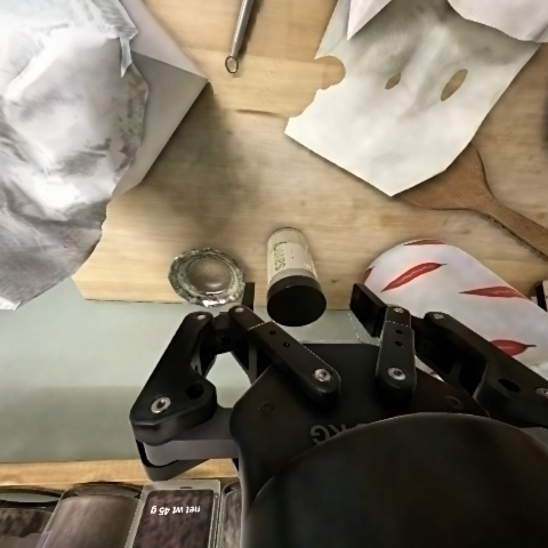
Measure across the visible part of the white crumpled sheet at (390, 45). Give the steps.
Physical span: about 14.7 cm
Edge pixels: (333, 12), (493, 105)
Apparent span = sqrt((493 - 333)^2 + (105 - 12)^2) = 185 px
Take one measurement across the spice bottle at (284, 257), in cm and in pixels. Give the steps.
Physical span: about 4.4 cm
Edge pixels: (267, 260), (310, 253)
Apparent span = sqrt((310 - 267)^2 + (260 - 253)^2) = 44 px
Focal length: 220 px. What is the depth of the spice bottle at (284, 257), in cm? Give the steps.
Depth = focal length * physical span / apparent span = 220 * 4.4 / 44 = 22.0 cm
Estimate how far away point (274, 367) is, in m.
0.083
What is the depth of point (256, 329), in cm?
9.3
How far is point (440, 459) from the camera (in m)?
0.033
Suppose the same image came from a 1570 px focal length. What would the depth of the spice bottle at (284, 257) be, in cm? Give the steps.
Depth = focal length * physical span / apparent span = 1570 * 4.4 / 44 = 157.0 cm
